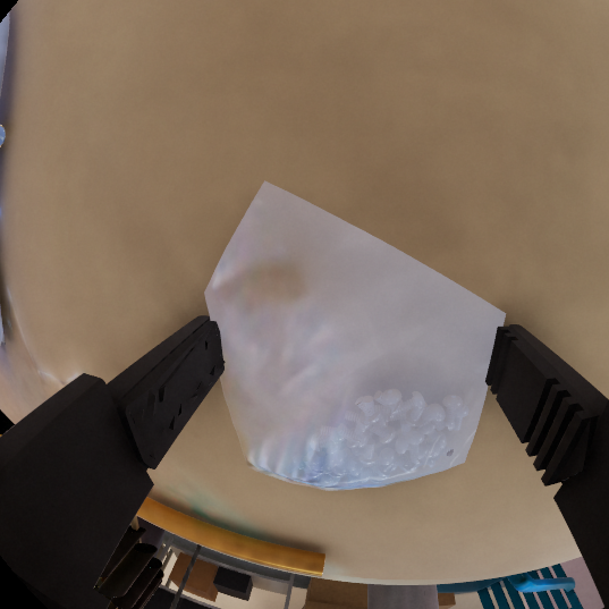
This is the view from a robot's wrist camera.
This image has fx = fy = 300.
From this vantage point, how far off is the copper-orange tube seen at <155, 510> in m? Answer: From the viewpoint of this photo, the copper-orange tube seen at <155, 510> is 0.117 m away.
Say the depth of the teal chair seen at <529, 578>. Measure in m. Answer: The z-distance from the camera to the teal chair seen at <529, 578> is 0.451 m.
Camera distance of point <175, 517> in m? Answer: The depth of point <175, 517> is 0.117 m.
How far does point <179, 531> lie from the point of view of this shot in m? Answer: From where the picture was taken, point <179, 531> is about 0.112 m away.
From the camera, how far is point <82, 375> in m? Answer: The photo places point <82, 375> at a depth of 0.039 m.
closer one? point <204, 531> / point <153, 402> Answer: Looking at point <204, 531> and point <153, 402>, the camera sits closer to point <153, 402>.
